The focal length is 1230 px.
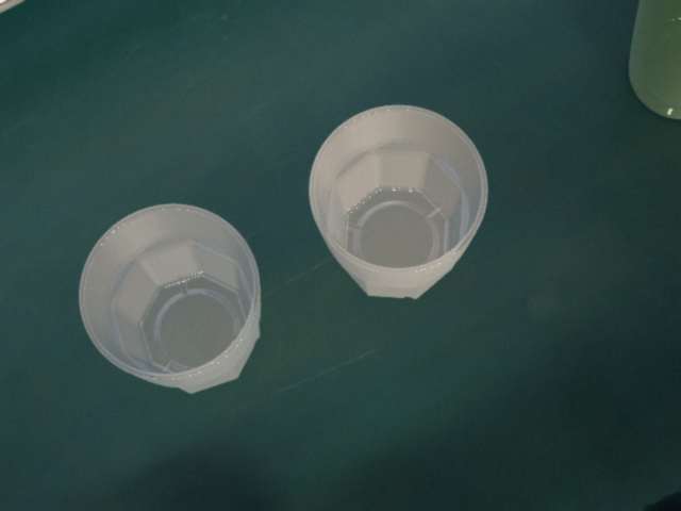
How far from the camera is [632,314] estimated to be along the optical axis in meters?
0.647

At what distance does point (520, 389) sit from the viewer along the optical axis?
25.12 inches

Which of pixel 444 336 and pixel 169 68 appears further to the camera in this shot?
pixel 169 68

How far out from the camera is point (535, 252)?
658 mm

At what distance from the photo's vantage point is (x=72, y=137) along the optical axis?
0.684m

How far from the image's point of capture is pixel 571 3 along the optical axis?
69.6 centimetres

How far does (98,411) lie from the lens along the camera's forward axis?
642mm

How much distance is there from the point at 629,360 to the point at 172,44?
307mm

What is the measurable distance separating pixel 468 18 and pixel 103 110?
0.696 feet

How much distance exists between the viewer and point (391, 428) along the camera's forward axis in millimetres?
635

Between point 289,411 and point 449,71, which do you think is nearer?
point 289,411

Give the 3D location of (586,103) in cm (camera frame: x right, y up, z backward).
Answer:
(13.6, 8.4, -68.0)

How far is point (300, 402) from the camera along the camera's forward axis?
64.0cm

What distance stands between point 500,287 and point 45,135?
0.872 ft

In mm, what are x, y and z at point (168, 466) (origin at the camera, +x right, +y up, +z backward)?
(-89, -109, -633)

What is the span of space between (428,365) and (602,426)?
0.095 m
